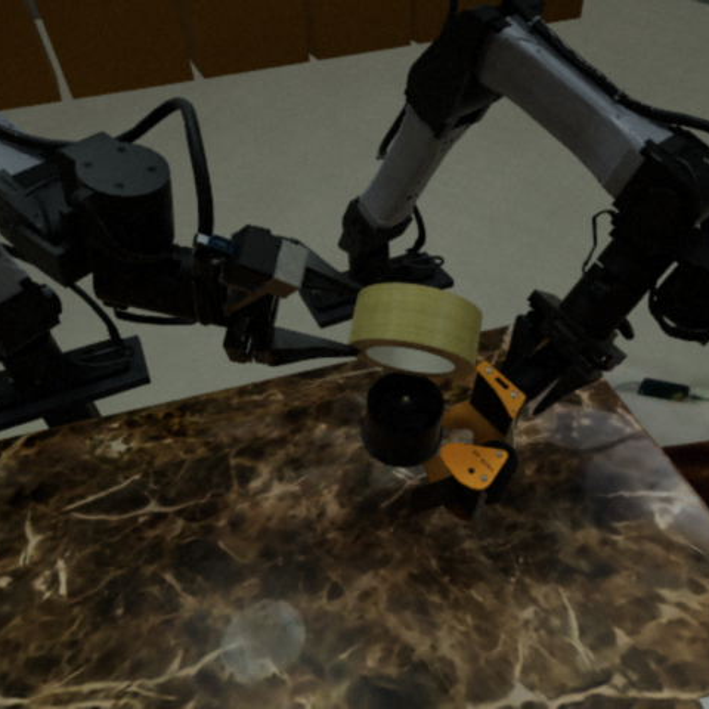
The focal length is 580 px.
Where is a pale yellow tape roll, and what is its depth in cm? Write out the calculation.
Position in the image: (384, 331)
Opposite edges: (353, 319), (478, 340)
Apparent span = √((478 - 353)² + (340 - 319)²) = 127 px
True span ≈ 10.4 cm
Distance from the camera = focal length · true span / apparent span = 580 · 10.4 / 127 = 47.5 cm
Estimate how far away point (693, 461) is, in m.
1.082
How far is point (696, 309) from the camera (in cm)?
50.3
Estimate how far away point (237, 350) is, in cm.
44.1
